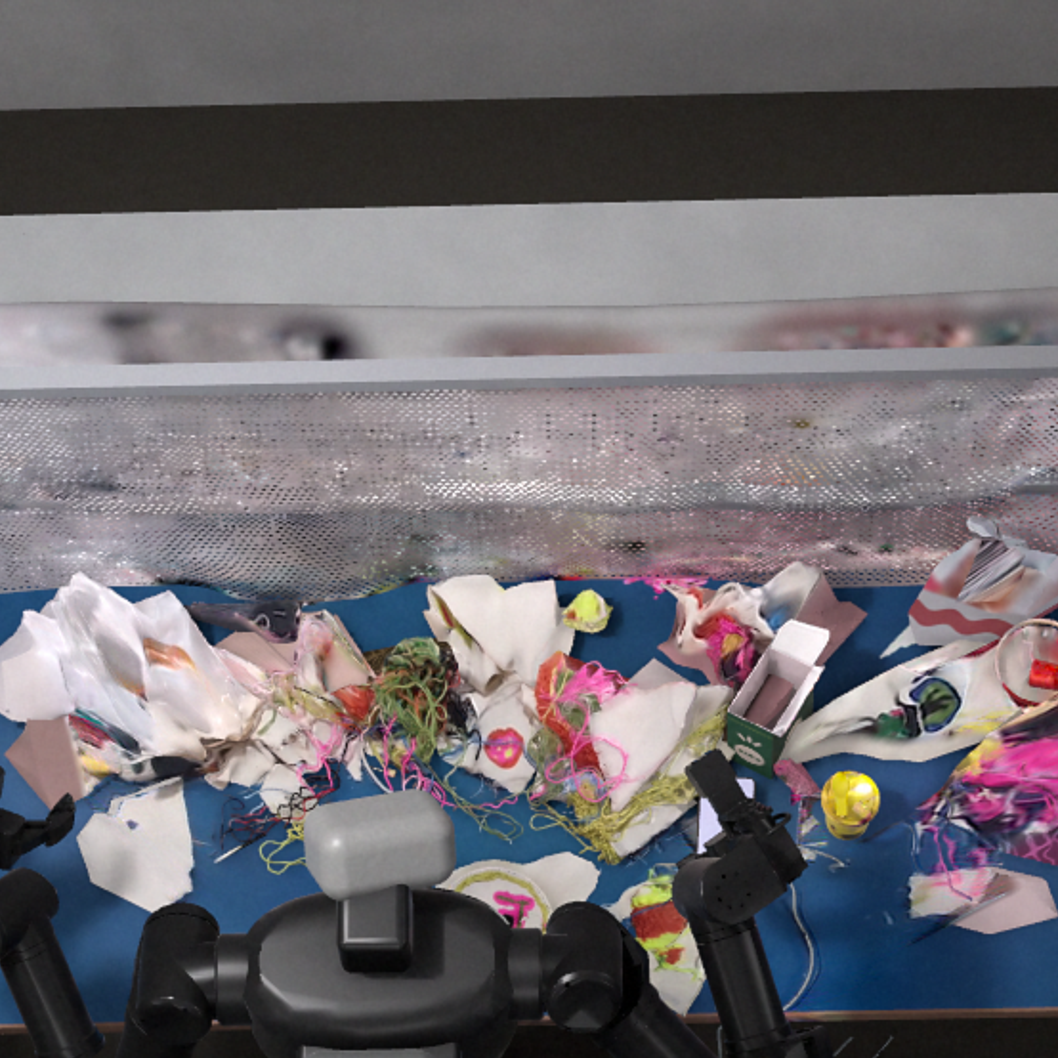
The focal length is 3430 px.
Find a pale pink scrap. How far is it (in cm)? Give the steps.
Position in the image: (999, 913)
Edges: (909, 900), (1053, 900)
Size in the image = 1053 - 909 = 144 px
Real size: about 18.7 cm
Distance = focal length * real size / size in the image = 3430 * 18.7 / 144 = 445.4 cm
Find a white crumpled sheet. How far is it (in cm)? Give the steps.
Position in the image: (134, 652)
Edges: (15, 633), (244, 700)
Size in the image = sqrt((244 - 15)^2 + (700 - 633)^2) = 239 px
Real size: about 32.8 cm
Distance = focal length * real size / size in the image = 3430 * 32.8 / 239 = 470.7 cm
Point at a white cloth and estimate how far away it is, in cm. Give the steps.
Position in the image: (148, 858)
Edges: (88, 869), (190, 835)
Size in the image = sqrt((190 - 88)^2 + (869 - 835)^2) = 108 px
Real size: about 14.1 cm
Distance = focal length * real size / size in the image = 3430 * 14.1 / 108 = 447.8 cm
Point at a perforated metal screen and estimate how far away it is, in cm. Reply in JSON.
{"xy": [264, 380], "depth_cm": 406.5}
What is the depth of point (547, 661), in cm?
452.2
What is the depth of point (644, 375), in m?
4.055
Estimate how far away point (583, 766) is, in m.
4.474
